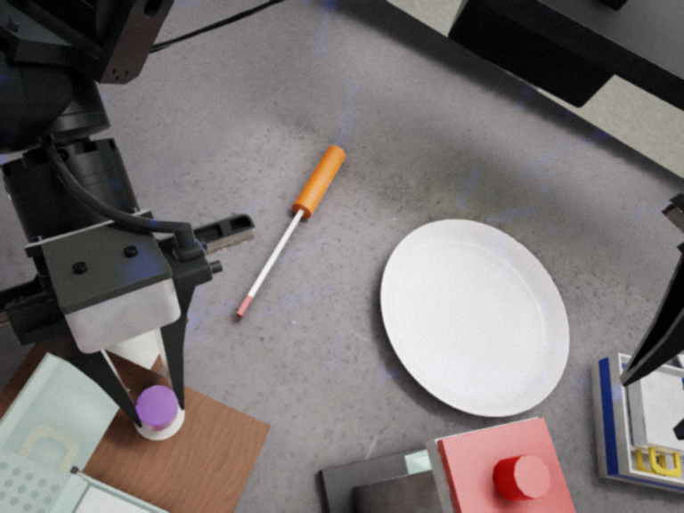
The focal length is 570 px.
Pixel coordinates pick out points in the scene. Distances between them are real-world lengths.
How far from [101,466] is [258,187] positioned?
11.08 inches

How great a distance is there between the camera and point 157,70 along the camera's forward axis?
0.554 metres

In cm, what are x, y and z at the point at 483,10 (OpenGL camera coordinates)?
(18.4, 32.1, -74.1)

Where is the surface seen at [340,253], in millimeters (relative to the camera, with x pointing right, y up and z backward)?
(-1, 3, -525)

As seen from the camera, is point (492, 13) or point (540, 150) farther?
point (492, 13)

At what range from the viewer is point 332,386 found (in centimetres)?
46.9

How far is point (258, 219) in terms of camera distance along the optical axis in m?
0.516

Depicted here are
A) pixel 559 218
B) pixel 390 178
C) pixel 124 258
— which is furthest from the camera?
pixel 559 218

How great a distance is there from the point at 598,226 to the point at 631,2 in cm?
24.9

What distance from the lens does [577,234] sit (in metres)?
0.619

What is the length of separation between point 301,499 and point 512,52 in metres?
0.636

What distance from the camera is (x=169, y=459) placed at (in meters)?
0.339

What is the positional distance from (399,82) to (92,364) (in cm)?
47.0

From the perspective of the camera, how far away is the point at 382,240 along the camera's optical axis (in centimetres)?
54.4

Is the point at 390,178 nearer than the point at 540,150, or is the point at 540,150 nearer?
the point at 390,178

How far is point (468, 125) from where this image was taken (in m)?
0.643

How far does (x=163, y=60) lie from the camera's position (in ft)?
1.841
